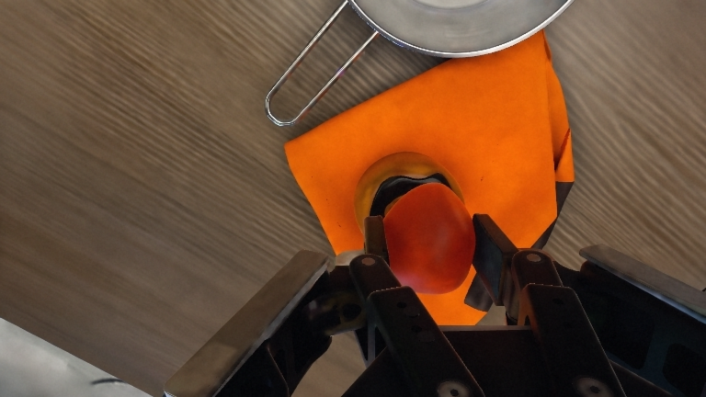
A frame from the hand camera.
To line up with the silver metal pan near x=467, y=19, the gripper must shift right.
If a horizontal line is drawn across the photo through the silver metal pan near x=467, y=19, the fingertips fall below it.
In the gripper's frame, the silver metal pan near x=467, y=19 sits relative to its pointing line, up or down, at 9.3cm up.
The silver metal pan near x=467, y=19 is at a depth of 19.9cm.
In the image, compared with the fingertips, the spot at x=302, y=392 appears lower.
